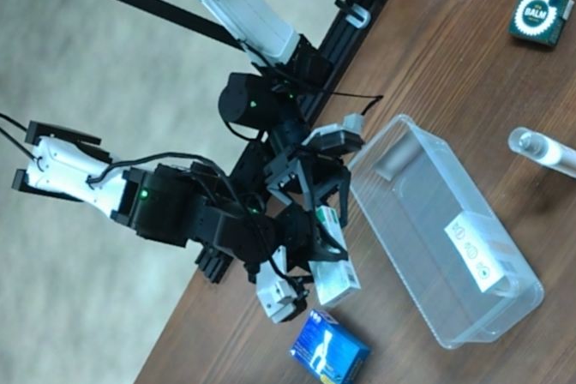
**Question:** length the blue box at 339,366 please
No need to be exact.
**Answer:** 0.1 meters

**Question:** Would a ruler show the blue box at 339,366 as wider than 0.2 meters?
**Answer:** Nope

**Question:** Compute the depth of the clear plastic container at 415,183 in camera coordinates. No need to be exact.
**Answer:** 1.4 meters

